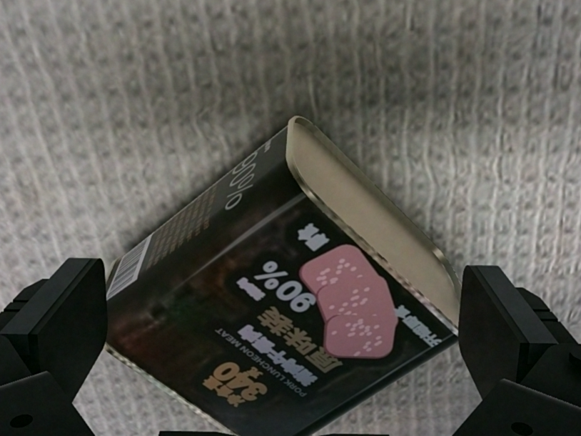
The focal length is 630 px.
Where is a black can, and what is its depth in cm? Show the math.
Pixel: (346, 314)
Edges: (169, 394), (400, 209)
Size in pixels = sqrt((400 - 169)**2 + (394 - 209)**2) = 296 px
True size ~ 10.4 cm
Depth = focal length * true size / size in pixels = 630 * 10.4 / 296 = 22.1 cm
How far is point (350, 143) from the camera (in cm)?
22.2
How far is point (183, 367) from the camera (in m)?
0.213
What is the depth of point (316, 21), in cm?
20.1
